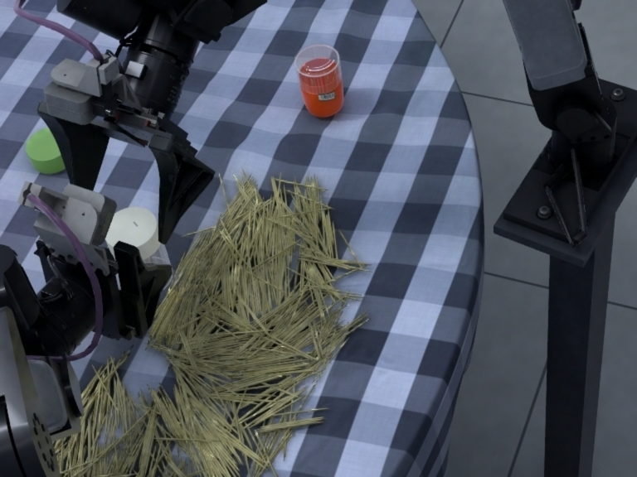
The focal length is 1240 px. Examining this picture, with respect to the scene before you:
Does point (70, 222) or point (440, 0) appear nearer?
point (70, 222)

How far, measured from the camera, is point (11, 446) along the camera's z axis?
70.9 cm

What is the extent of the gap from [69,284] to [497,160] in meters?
1.345

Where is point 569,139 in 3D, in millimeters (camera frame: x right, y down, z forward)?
(245, -97, 1212)

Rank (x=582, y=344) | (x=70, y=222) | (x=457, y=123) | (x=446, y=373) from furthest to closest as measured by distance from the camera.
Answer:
(x=582, y=344)
(x=457, y=123)
(x=446, y=373)
(x=70, y=222)

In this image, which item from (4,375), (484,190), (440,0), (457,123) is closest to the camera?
(4,375)

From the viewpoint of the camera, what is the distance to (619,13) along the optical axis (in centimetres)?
247.8

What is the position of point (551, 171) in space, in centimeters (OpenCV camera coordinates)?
(23.6, -6.9, 125.8)

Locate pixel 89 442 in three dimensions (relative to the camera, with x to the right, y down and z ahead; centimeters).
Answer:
(-21.3, 19.0, 115.6)

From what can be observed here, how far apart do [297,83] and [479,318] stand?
0.788 metres

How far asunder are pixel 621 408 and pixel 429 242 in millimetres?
825

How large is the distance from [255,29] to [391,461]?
604 mm

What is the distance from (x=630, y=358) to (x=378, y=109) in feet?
2.724

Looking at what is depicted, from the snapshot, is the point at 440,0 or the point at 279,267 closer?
the point at 279,267

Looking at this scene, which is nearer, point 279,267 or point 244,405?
point 244,405

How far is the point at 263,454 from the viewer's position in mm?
1127

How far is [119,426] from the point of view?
116.8cm

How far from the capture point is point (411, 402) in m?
1.142

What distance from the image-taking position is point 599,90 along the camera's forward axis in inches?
45.22

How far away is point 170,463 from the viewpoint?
112.9 centimetres

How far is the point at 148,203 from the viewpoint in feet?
4.259

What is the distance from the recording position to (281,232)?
128.2cm

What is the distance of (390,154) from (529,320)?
2.669 feet
